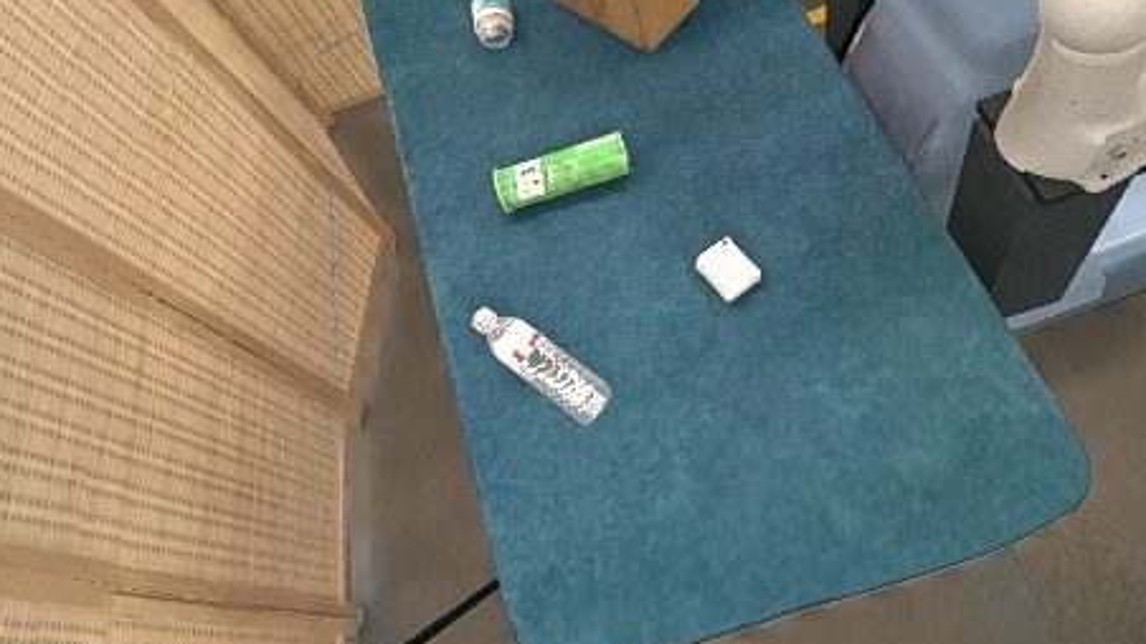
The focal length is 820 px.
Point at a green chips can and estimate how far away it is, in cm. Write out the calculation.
Pixel: (526, 176)
Edge pixels: (501, 192), (626, 150)
Size in the image = sqrt((626 - 501)^2 + (192 - 150)^2) = 132 px
True size: about 19.7 cm
Distance from the camera = focal length * true size / size in the image = 820 * 19.7 / 132 = 122.4 cm
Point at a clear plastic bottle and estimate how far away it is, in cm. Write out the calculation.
Pixel: (581, 389)
Edge pixels: (486, 322), (603, 409)
Size in the image = sqrt((603 - 486)^2 + (409 - 322)^2) = 146 px
True size: about 20.6 cm
Distance from the camera = focal length * true size / size in the image = 820 * 20.6 / 146 = 115.7 cm
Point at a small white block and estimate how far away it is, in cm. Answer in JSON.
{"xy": [731, 277], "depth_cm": 110.4}
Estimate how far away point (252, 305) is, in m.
1.72
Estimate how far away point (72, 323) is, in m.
1.27
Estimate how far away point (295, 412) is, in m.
1.82
